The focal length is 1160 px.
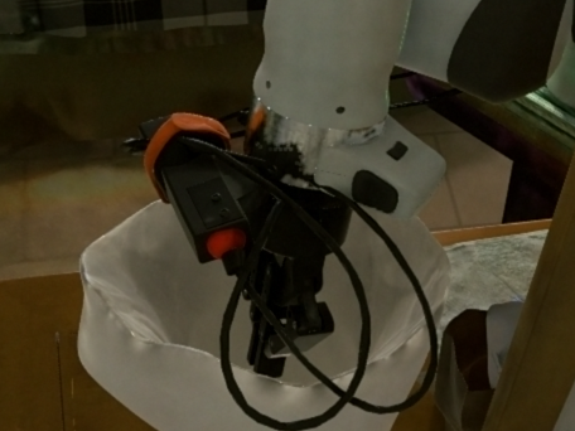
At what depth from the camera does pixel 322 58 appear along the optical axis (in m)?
0.68

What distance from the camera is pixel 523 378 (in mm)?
720

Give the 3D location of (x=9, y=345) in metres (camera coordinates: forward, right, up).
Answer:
(1.176, -0.281, -0.132)

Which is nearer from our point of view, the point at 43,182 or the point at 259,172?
the point at 259,172

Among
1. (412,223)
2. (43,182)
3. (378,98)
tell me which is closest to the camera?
(378,98)

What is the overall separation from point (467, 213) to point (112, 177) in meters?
0.78

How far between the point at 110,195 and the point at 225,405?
177.4 centimetres

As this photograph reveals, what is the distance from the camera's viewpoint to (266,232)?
68.1 centimetres

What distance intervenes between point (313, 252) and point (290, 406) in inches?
4.10

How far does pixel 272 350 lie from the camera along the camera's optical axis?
2.655 feet

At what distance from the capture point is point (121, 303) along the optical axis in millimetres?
812

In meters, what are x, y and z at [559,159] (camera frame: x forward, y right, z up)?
(1.541, 0.364, 0.075)

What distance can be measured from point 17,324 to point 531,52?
0.67m

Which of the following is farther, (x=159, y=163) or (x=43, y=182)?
(x=43, y=182)

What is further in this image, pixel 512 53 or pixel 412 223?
pixel 412 223

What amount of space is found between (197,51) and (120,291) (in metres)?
1.62

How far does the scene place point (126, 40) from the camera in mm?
2298

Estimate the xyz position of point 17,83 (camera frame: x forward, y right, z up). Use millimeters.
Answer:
(2425, -561, 273)

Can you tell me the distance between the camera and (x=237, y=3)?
87.95 inches

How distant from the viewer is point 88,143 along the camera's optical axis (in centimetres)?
262.8

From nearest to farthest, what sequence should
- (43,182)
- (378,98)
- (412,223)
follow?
(378,98) < (412,223) < (43,182)

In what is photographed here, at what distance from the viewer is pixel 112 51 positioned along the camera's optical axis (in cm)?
231.1

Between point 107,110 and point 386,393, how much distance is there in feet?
6.04
